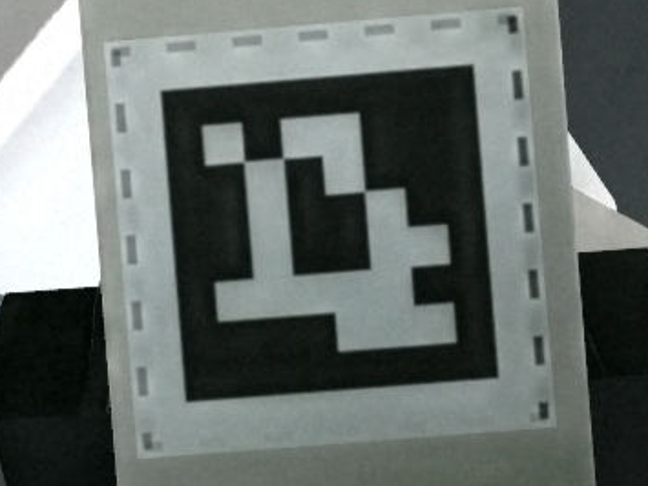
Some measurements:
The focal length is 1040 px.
1. What is the Euclidean distance between the spot at <256, 322> and the spot at <62, 254> in meters? Number only.
0.128
2. What's the camera's distance to the spot at <528, 116> in meters? Number only.
0.065
3. When you look at this photo, can you tell me which of the two, the spot at <256, 322> or the spot at <62, 254>, is positioned farther away from the camera that took it?
spot at <62, 254>
4. What's the range from the camera to the spot at <460, 384> in meters? Number only.
0.066
5. Need depth of the spot at <135, 192> from the camera. Measure in meters. Number only.
0.064
6. Does the spot at <393, 291> lie beyond 0.09 m of the camera?
no
